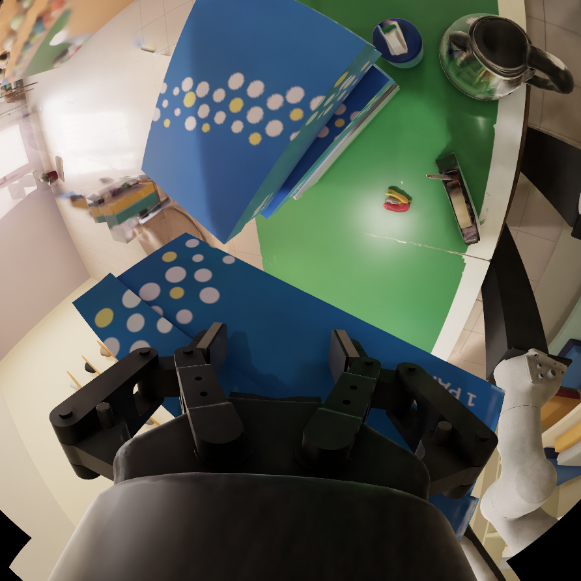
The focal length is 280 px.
Along the viewing direction, how far away is the stacked blue shoebox located at column 234, row 38?
Roughly 0.182 m
Depth of the steel kettle located at column 492, row 67 from the viewer?
Roughly 0.194 m
Compute the depth of the spot at pixel column 263, row 294 in camera coordinates.
Roughly 0.201 m
Please estimate how far the steel kettle located at column 492, row 67 lies from the stacked blue shoebox located at column 234, row 38.
Roughly 0.304 m
Quick one: the spot at pixel column 277, row 568 nearer the lens than the spot at pixel column 510, row 307?
Yes
distance camera the spot at pixel column 324, row 367
Roughly 0.159 m
Kindly provide the distance between the spot at pixel column 492, row 75 and the spot at pixel column 277, row 568.
Roughly 0.451 m
